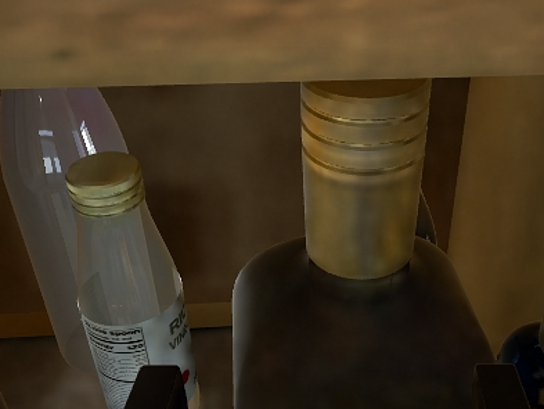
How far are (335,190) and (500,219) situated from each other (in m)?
0.221

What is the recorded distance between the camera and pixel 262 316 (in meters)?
0.180

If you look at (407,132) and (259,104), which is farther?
(259,104)

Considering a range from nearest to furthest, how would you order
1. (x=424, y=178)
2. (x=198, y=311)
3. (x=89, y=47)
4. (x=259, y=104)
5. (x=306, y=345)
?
(x=89, y=47) < (x=306, y=345) < (x=259, y=104) < (x=424, y=178) < (x=198, y=311)

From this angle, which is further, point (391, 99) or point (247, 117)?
point (247, 117)

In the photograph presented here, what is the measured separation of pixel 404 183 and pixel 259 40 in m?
0.061

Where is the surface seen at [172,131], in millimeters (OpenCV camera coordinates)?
(-62, -46, 410)

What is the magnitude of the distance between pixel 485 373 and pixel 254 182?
32.5cm

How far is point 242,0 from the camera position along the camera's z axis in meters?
0.102

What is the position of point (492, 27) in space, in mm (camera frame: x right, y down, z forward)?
(37, -30, 104)

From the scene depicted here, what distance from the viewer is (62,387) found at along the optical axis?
0.429 metres

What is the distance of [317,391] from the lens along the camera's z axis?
0.163 meters

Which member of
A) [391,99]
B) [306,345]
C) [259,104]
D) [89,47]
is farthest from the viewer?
[259,104]

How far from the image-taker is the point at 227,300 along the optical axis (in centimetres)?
48.9

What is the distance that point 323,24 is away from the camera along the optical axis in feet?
0.341

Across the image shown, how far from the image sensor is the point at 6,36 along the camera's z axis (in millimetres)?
105

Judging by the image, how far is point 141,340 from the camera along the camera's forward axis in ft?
1.119

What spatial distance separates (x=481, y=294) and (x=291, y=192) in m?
0.141

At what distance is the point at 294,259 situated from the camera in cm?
19.1

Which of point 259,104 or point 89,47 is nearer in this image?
point 89,47

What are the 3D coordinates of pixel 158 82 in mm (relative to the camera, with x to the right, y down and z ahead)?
(-19, -20, 110)

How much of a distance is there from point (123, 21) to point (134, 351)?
0.267m

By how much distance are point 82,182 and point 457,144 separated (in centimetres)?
23.8
